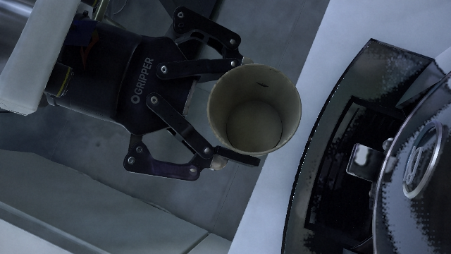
<question>How wide must the gripper open to fit around the brown cup at (246, 104) (mm)? Leave out the unit.</question>
<answer>71</answer>
<question>How far off is the brown cup at (246, 104) from the slotted drip tray at (350, 209) (mm)? Leave out the unit.</question>
<answer>152</answer>
<question>Distance of the slotted drip tray at (350, 209) from the lens (mm)? Leave out the unit.</question>
<answer>427</answer>
